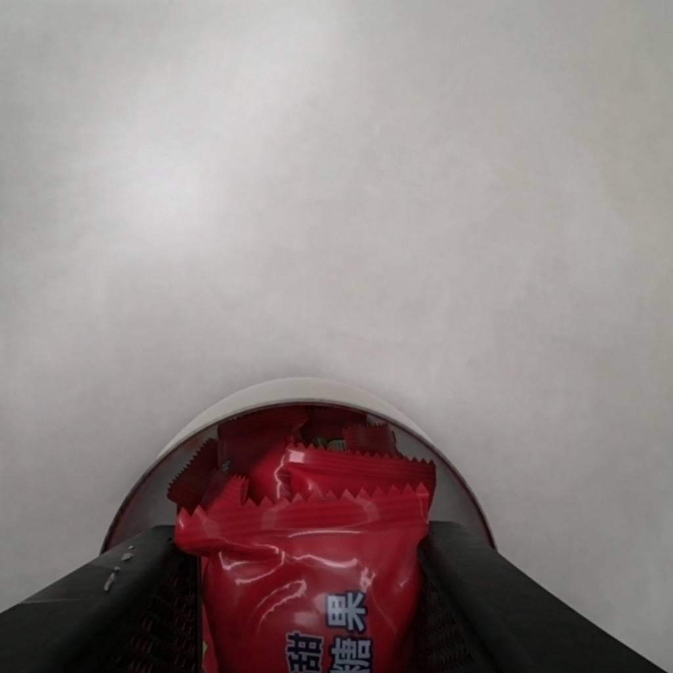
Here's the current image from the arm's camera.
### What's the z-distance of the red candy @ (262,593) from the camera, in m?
~0.059m

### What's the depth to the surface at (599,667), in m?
~0.035m

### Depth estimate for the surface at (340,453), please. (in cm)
~10.0cm

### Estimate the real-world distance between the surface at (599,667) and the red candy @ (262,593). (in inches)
~1.4in

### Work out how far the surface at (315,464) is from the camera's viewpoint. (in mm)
~97mm

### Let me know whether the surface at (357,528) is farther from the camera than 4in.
no

